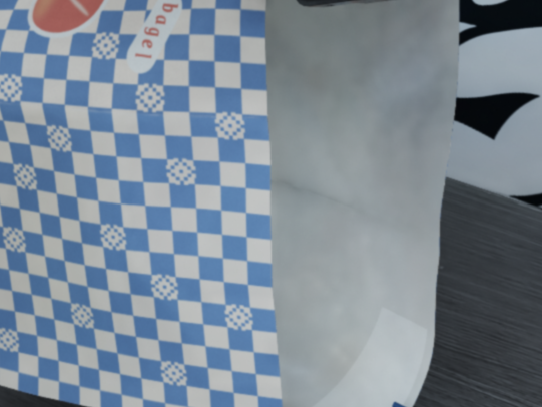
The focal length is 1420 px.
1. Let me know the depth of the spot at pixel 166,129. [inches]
Around 24.9 in.
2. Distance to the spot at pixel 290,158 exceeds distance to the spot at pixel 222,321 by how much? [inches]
Around 9.3 in.
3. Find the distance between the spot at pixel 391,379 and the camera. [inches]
Around 32.2 in.
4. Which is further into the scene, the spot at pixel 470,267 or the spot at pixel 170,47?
The spot at pixel 470,267.
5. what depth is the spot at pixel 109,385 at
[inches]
Around 27.5 in.
